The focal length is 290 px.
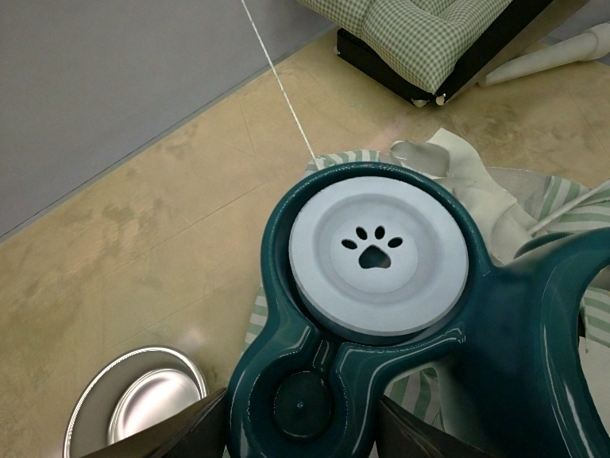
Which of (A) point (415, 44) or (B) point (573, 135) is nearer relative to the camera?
(A) point (415, 44)

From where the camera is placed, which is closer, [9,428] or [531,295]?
[531,295]

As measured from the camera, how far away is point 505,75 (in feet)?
1.452

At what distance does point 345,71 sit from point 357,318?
0.489 m

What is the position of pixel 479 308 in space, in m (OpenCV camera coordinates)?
(0.074, 0.033, 0.121)

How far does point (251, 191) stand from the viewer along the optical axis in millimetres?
385

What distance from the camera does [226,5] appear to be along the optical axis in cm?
43.3

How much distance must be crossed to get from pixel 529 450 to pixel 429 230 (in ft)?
0.302

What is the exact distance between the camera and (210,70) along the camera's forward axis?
47.4 centimetres

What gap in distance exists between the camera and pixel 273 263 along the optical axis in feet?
0.467

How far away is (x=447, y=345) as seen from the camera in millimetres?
119

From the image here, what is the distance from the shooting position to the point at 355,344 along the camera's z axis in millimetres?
122

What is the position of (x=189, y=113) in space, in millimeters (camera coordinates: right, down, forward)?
(-198, -198, 492)

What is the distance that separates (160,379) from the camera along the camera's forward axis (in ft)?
0.914

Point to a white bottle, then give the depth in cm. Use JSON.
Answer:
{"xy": [594, 41], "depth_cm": 43.9}

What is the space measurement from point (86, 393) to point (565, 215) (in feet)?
1.573

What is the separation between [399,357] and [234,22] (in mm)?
532

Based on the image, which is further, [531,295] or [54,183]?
[54,183]
